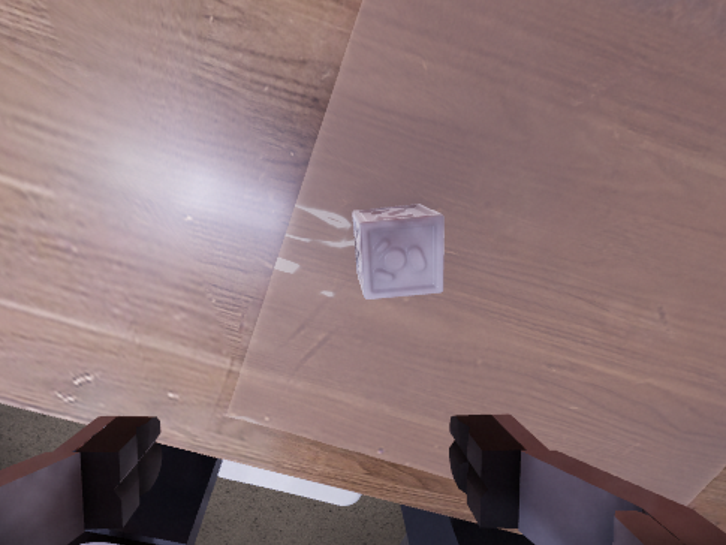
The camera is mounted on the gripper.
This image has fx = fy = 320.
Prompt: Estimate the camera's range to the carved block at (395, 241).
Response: Somewhere near 8.1 inches.

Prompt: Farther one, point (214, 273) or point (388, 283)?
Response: The more distant is point (214, 273).

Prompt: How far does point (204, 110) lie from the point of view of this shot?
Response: I'd estimate 8.3 inches.

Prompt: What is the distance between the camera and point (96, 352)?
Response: About 10.2 inches.

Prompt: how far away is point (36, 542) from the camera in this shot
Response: Maybe 2.2 inches.

